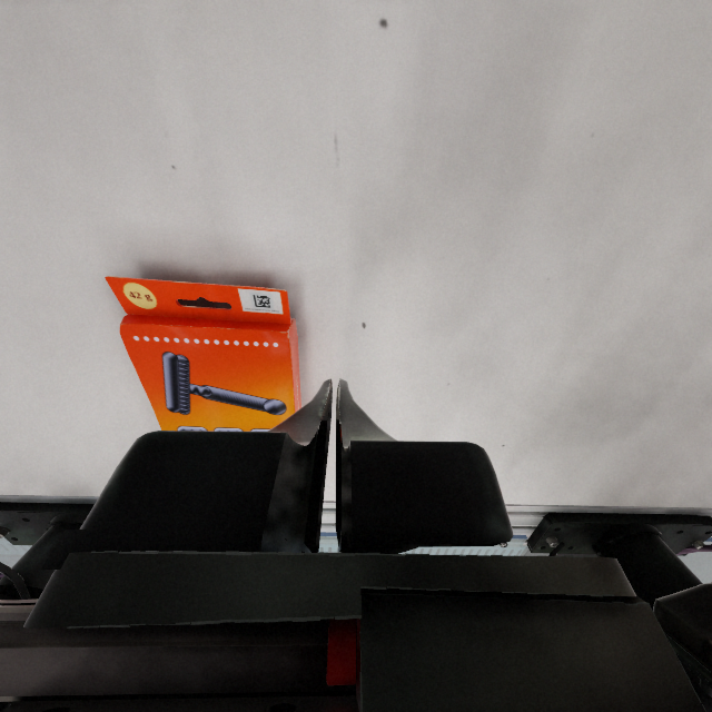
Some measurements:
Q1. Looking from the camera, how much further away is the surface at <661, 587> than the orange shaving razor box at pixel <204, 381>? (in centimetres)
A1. Around 7.9 centimetres.

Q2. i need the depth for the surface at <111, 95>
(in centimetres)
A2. Around 12.1 centimetres.

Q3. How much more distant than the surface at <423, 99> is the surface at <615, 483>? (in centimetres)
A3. Around 14.9 centimetres.

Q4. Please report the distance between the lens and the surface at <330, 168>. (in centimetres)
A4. Around 13.6 centimetres.

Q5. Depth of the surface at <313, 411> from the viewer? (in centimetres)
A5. Around 9.9 centimetres.

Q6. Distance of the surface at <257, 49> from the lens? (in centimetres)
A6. Around 11.5 centimetres.

